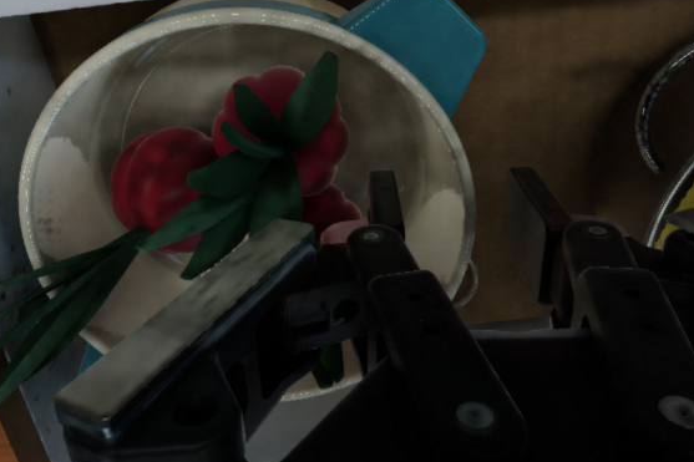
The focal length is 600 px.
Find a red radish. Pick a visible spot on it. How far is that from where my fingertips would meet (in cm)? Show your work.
Where the fingertips would meet: at (449, 195), depth ≈ 17.2 cm
Red radish: at (264, 118), depth ≈ 14.9 cm
Forward = object depth − fingertip depth = 14.9 − 17.2 = -2.3 cm
Right of the fingertips ≈ -4.9 cm
Down from the fingertips ≈ -1.8 cm
Distance = √(forward² + right² + down²) = √((-2.3)² + (-4.9)² + (-1.8)²) = 5.7 cm
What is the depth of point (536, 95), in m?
0.214
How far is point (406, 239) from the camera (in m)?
0.221
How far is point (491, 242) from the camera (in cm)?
24.5
